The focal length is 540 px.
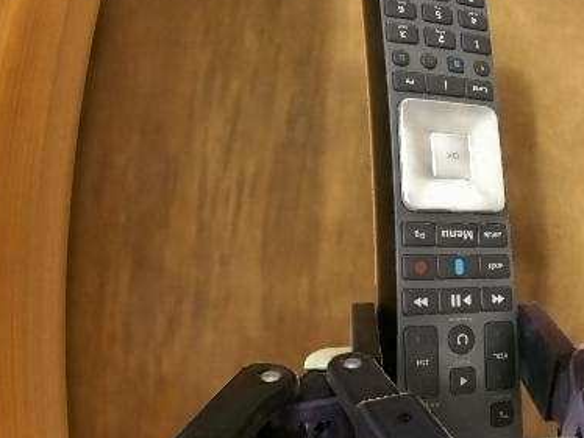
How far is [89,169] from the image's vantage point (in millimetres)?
235

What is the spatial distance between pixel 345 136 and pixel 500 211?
111 millimetres

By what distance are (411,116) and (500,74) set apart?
0.15m

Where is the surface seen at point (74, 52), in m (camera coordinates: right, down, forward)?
(-0.093, -0.071, 0.212)

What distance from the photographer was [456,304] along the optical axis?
5.95 inches

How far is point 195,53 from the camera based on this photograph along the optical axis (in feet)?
0.82

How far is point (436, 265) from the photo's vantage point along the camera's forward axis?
0.500 ft

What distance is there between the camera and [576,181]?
0.28 m

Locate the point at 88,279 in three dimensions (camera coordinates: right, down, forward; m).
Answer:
(-0.091, 0.025, 0.231)

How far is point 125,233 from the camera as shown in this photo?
0.773ft

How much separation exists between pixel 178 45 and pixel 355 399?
199 mm

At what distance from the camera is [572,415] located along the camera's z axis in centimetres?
10.0

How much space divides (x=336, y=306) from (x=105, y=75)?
153 millimetres

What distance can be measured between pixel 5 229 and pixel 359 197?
0.16 metres

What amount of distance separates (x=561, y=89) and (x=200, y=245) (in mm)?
218

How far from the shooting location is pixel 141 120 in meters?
0.24

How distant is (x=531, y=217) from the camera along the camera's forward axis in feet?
0.89

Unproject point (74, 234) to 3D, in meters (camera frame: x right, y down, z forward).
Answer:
(-0.098, 0.005, 0.231)
